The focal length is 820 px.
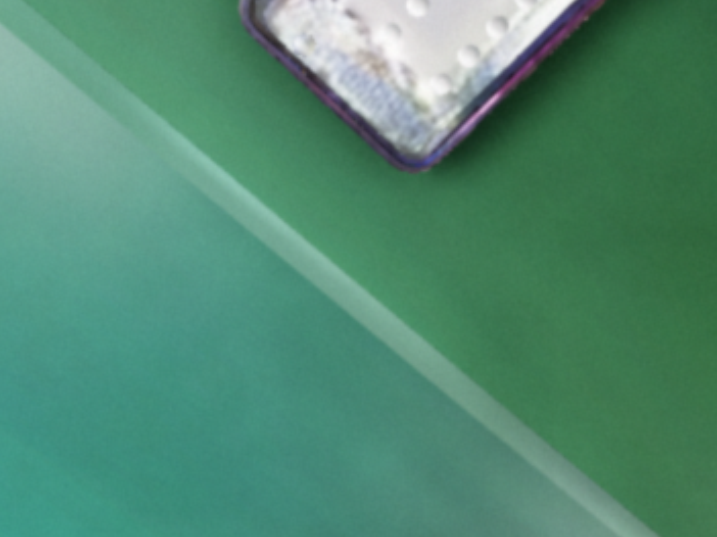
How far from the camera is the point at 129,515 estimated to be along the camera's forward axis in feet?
0.599

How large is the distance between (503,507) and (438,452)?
0.022 metres

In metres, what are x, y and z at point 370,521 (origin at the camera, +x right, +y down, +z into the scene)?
(0.001, 0.057, 0.193)

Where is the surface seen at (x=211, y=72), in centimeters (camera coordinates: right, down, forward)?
(-2.8, -3.6, 14.5)

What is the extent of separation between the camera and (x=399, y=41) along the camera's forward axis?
138 mm

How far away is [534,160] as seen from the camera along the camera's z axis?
6.39 inches

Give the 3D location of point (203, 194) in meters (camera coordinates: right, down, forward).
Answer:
(-0.031, -0.014, 0.154)

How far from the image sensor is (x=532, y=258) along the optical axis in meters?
0.171

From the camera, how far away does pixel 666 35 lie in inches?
6.15

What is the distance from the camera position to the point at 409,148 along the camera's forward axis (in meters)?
0.146

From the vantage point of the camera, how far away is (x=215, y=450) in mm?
179

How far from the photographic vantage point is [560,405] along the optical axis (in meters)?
0.187

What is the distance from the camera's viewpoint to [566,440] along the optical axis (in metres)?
0.191
